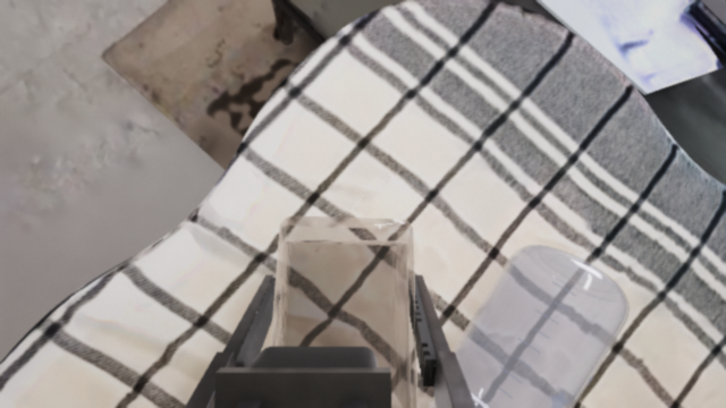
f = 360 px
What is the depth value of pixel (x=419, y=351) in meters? It's 0.136 m away.
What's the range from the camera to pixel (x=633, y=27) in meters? About 0.397 m from the camera.
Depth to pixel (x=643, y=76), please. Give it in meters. The depth is 0.391 m.
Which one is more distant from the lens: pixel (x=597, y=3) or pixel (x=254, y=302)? My answer is pixel (x=597, y=3).
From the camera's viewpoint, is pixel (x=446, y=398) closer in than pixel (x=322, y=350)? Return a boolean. False
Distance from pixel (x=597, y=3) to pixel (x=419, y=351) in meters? 0.445 m
